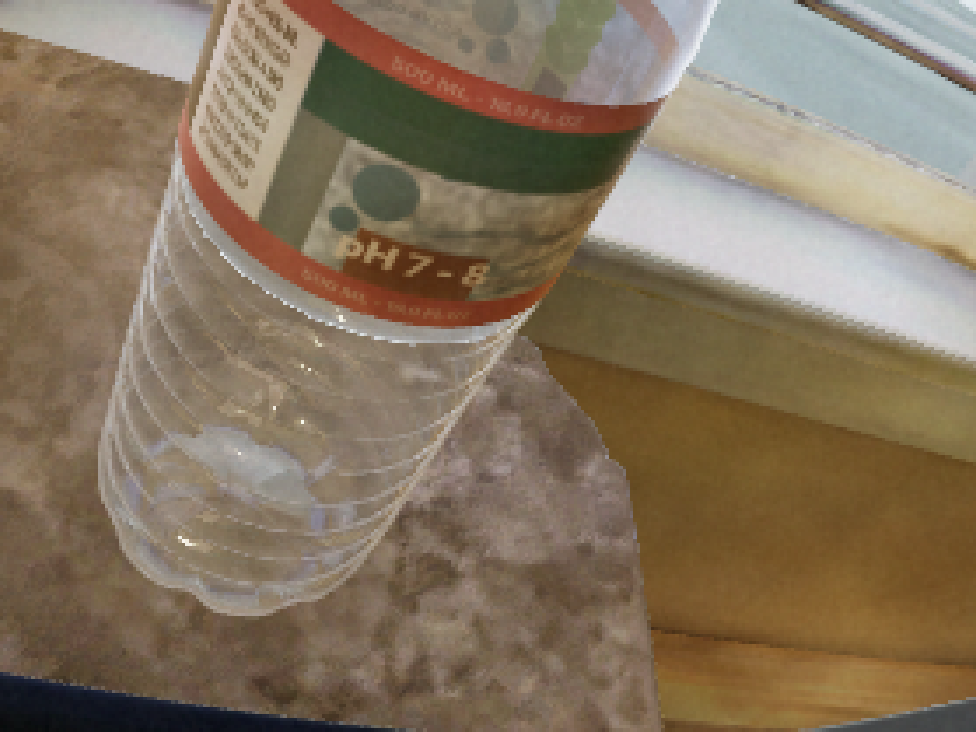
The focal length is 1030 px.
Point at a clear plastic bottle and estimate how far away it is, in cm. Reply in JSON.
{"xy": [386, 47], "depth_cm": 11.2}
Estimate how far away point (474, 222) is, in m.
0.13
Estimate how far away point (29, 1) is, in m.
0.42
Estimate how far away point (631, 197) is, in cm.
46.4
